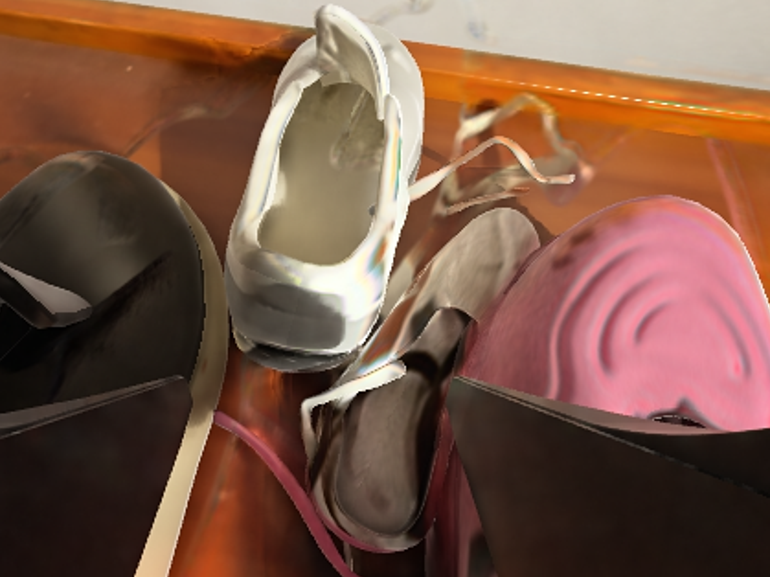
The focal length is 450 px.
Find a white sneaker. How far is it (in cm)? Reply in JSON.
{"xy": [315, 208], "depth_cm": 23.4}
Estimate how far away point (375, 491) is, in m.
0.194
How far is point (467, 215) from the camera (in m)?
0.266
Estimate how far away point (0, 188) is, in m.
0.268
